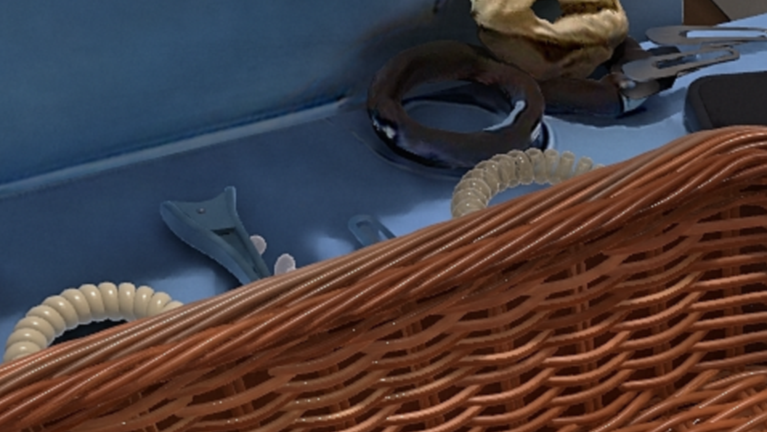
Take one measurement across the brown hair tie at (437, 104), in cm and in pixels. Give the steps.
True span: about 5.3 cm
Edges: (367, 104), (545, 104)
Span in the image = 545 - 367 = 178 px
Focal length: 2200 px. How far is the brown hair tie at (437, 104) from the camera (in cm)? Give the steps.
Distance = focal length * true span / span in the image = 2200 * 5.3 / 178 = 65.5 cm
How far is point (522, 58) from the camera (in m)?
0.669
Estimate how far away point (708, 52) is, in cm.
68.5
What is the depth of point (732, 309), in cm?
57.3
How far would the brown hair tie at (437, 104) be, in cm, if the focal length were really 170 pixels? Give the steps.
Distance = focal length * true span / span in the image = 170 * 5.3 / 178 = 5.1 cm
